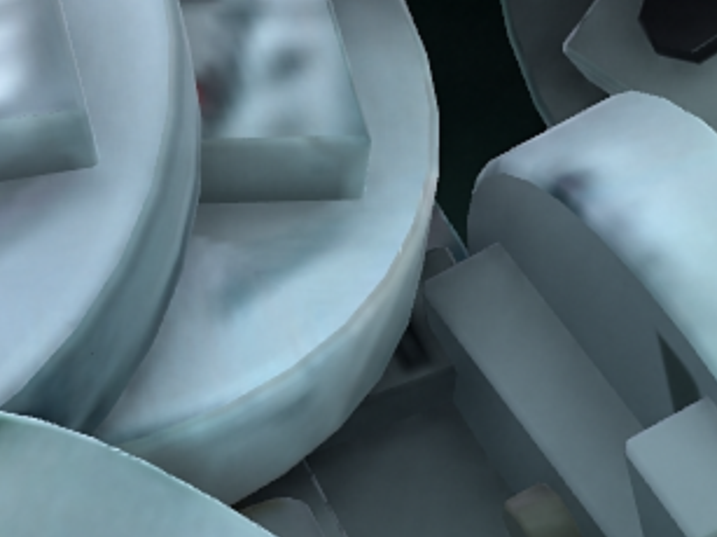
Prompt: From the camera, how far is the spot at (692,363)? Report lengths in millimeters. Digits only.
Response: 471

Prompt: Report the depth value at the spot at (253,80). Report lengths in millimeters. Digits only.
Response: 499

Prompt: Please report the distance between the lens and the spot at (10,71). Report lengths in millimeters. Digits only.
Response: 467

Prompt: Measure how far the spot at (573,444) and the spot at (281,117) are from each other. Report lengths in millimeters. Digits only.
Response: 44

